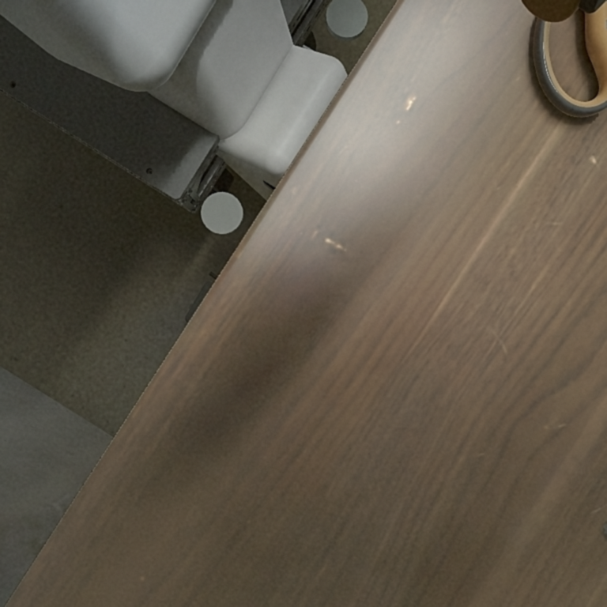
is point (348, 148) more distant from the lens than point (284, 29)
No

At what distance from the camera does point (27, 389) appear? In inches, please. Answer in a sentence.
The distance between the lens and point (27, 389) is 42 inches.

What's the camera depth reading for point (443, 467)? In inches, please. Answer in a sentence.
The estimated depth of point (443, 467) from the camera is 10 inches.

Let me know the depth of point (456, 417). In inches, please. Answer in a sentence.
The estimated depth of point (456, 417) from the camera is 10 inches.

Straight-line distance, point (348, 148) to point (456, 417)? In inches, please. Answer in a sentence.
Between point (348, 148) and point (456, 417), the distance is 6 inches.

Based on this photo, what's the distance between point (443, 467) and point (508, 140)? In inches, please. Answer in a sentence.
A string stretched from point (443, 467) to point (508, 140) would measure 7 inches.

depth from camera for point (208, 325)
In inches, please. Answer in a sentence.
Seen from the camera, point (208, 325) lies at a depth of 10 inches.

